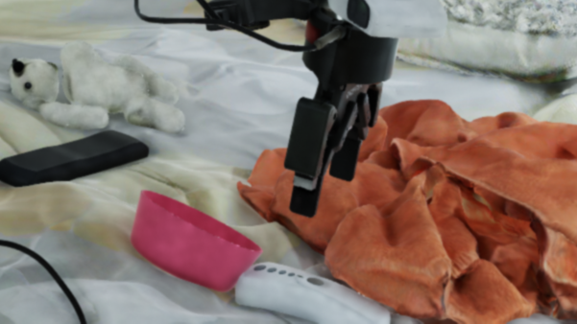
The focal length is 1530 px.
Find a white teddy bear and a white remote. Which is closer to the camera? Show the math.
White teddy bear: pixel (138, 98), depth ≈ 170.9 cm
White remote: pixel (281, 291), depth ≈ 129.6 cm
Comparison: 129.6 < 170.9
Closer to the camera: white remote
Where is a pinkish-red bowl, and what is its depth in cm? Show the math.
Location: (198, 238)
Edge pixels: (134, 217), (244, 272)
Size in the image = √((244 - 134)² + (272 - 217)²) = 123 px
Physical size ≈ 10.5 cm
Distance from the camera = focal length × physical size / size in the image = 1530 × 10.5 / 123 = 130.6 cm
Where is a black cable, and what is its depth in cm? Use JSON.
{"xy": [44, 266], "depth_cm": 123.1}
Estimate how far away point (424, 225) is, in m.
1.313
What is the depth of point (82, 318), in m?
1.199
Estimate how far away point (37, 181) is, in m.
1.482
